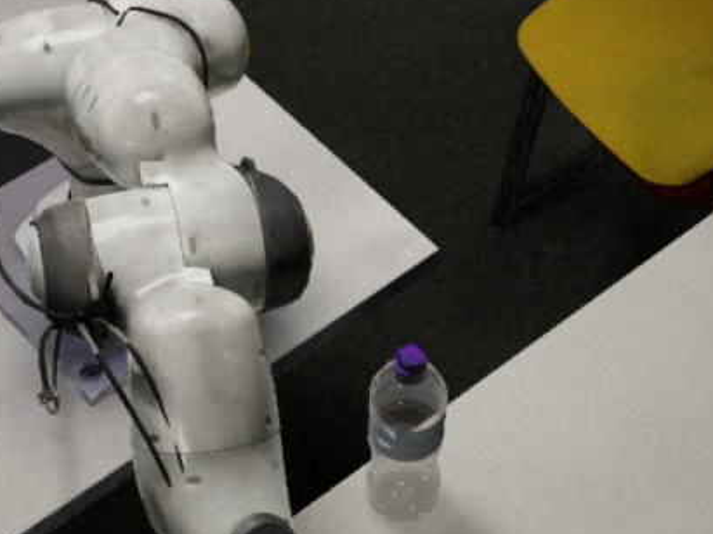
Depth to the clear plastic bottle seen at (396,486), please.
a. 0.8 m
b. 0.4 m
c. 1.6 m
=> c
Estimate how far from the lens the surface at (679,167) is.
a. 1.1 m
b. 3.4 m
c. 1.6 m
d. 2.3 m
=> d
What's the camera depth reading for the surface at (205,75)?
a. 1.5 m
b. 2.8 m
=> a
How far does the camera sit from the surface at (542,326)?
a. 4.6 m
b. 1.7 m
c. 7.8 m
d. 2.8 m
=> d
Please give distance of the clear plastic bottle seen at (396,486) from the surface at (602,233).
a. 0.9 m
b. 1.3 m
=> b
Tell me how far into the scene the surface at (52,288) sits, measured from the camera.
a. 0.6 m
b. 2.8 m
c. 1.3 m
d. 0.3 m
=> c
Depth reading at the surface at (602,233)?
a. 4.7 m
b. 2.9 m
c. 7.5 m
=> b
